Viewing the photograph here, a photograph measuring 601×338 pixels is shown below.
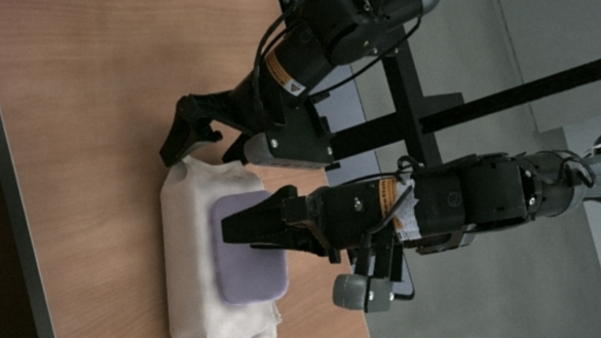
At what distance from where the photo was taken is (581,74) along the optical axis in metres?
1.12

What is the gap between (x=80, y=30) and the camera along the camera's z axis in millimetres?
765

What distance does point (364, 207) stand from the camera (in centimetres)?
62.2

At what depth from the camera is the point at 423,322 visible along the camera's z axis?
2482mm

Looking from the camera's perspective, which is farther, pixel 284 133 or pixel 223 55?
pixel 223 55

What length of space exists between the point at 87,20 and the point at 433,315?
2002mm

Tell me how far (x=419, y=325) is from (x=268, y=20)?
168.4 centimetres

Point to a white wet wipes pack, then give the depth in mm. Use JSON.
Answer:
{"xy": [249, 282], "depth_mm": 724}

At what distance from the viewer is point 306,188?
0.98 metres

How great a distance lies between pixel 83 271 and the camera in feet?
2.29

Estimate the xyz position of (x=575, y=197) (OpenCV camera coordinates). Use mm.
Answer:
(244, 25, 641)

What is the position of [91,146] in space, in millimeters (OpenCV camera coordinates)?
(-206, -22, 740)

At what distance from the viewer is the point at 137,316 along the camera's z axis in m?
0.73

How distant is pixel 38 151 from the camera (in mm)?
694

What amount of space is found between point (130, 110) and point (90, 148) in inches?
2.78

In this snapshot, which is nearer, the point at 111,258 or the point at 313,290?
the point at 111,258

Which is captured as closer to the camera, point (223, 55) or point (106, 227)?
point (106, 227)

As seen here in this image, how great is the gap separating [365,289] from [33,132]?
34.5 centimetres
